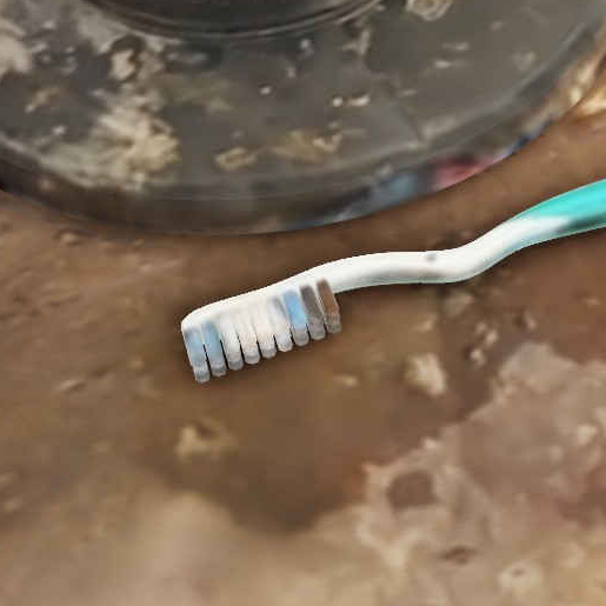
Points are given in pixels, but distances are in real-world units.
[request] I want to know how far the point at (211, 439) is from the point at (160, 371).
[reply] 1.0 inches
[request] Can you tell how far the point at (417, 352) is from the camera?
[reply] 13.4 inches
[request] How far away from the viewer does the point at (586, 517) sit?
[reply] 12.1 inches
[request] Find the depth of the point at (108, 531).
[reply] 12.5 inches
[request] From where this photo was taken, how far away is the point at (14, 559)?
[reply] 12.4 inches
